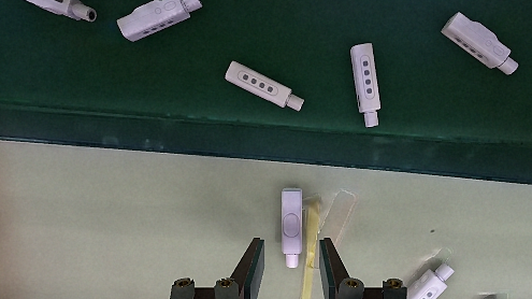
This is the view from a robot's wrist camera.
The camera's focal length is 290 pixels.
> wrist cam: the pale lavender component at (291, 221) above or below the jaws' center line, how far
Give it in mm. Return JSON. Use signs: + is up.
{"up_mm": 19}
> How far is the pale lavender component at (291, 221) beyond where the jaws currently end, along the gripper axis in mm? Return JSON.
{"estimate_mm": 11}
